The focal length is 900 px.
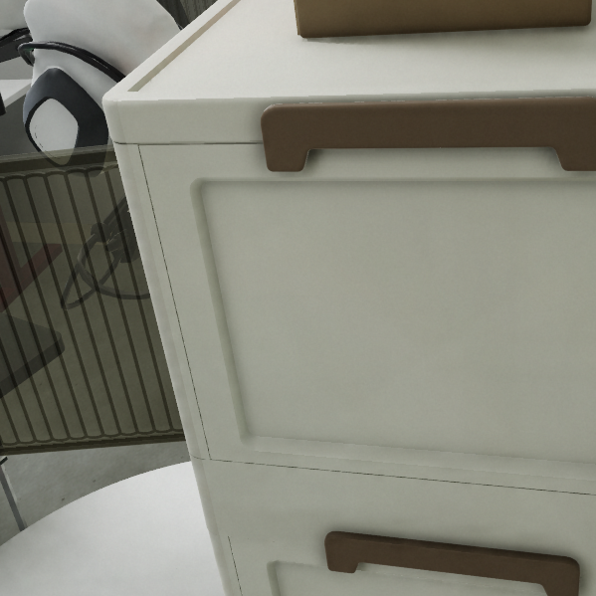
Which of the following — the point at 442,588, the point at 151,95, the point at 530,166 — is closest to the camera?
the point at 530,166

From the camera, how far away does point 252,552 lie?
571 millimetres

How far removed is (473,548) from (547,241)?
201 millimetres

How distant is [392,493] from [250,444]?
0.283ft

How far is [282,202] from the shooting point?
0.432 meters

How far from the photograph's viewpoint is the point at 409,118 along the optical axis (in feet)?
1.253

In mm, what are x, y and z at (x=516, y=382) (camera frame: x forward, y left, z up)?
(454, -111, -43)

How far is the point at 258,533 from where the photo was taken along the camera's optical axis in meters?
0.559

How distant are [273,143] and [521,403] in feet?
0.608

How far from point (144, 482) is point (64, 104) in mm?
833

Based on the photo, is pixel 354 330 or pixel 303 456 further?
pixel 303 456

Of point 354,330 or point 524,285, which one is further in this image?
point 354,330

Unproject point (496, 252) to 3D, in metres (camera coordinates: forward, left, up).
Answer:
(0.418, -0.093, 0.021)

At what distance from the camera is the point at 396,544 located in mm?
525

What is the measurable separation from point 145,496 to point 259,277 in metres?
1.000

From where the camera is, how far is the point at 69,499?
248.7cm

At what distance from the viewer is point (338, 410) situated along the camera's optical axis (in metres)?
0.494

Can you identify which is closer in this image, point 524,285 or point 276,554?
point 524,285

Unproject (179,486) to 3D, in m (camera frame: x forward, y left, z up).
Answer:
(1.394, 0.184, -0.293)

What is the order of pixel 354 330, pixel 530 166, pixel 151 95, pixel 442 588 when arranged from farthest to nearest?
pixel 442 588, pixel 354 330, pixel 151 95, pixel 530 166

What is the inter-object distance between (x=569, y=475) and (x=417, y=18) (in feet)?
0.822

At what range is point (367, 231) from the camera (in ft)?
1.408

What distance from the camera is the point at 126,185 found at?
44.6cm
